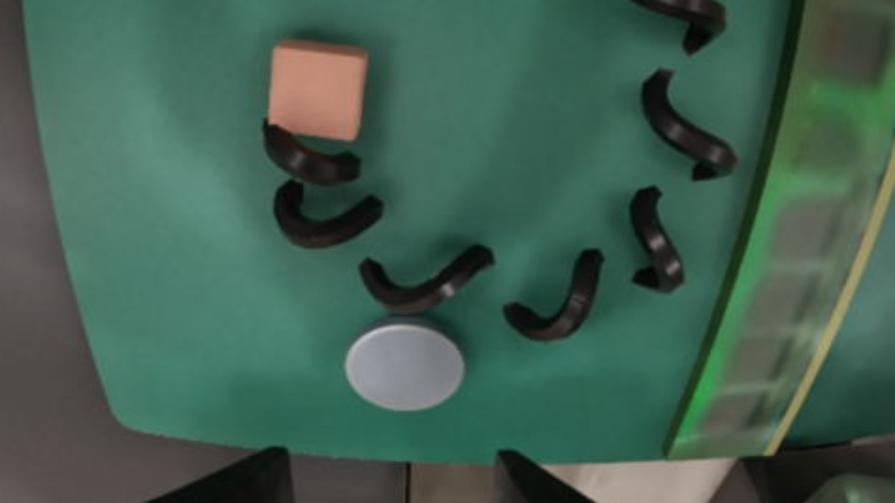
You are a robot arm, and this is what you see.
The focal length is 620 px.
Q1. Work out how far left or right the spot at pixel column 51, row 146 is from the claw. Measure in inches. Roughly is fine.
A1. From here, 2 inches to the left.

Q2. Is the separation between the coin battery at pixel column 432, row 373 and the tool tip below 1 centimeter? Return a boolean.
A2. False

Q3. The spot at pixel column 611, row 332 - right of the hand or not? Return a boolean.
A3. True

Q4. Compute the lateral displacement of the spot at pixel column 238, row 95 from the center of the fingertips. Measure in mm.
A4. 21 millimeters to the left or so.

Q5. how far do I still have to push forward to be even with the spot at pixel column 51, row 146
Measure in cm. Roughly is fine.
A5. 1 centimeter.

